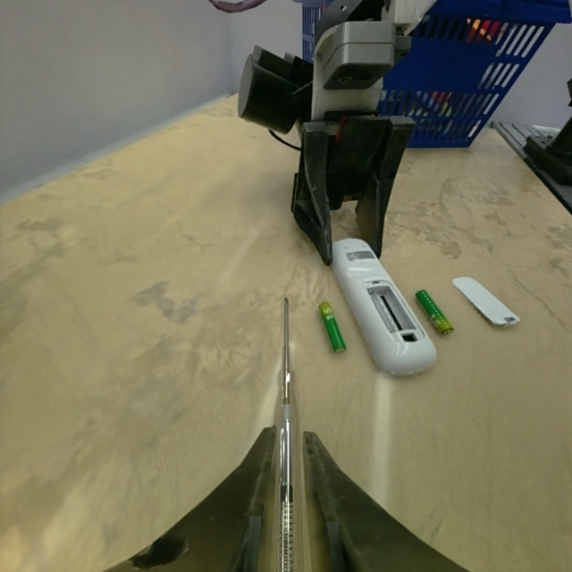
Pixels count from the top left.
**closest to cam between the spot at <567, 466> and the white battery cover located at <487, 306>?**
spot at <567, 466>

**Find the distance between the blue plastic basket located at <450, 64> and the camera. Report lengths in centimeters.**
40.9

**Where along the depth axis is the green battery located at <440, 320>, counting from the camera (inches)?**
8.3

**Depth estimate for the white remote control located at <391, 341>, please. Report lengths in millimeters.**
181

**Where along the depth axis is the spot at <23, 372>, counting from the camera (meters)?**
0.173

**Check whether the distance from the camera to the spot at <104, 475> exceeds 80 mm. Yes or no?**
Yes.

